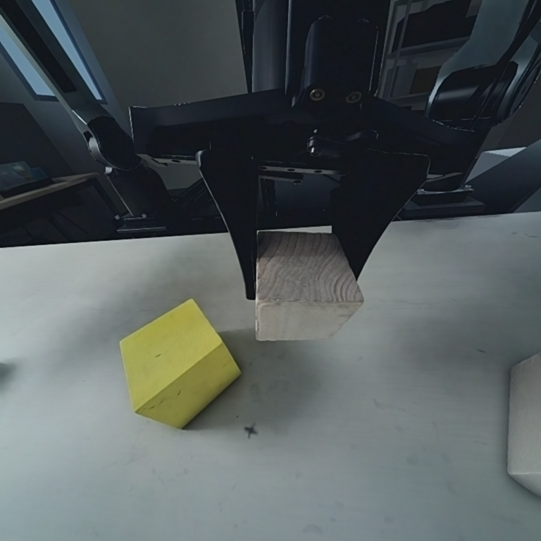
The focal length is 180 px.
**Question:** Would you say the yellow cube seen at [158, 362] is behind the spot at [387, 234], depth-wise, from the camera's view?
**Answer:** no

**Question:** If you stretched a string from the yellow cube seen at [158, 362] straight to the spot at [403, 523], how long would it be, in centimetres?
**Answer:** around 17.1 cm

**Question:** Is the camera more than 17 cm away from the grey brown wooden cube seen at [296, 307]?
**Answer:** no

